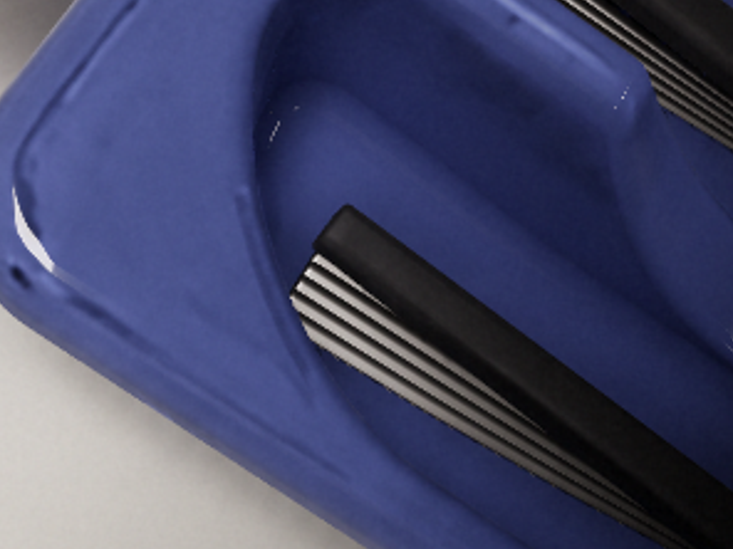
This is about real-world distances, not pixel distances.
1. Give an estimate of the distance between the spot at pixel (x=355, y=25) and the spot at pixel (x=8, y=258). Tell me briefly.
Best guess: 66 millimetres.
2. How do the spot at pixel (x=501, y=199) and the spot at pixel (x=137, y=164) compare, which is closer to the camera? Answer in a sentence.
Pretty sure it's the spot at pixel (x=137, y=164).
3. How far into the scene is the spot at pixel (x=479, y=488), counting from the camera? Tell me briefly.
Depth: 242 millimetres.
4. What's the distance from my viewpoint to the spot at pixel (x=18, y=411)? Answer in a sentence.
It's roughly 228 millimetres from the lens.
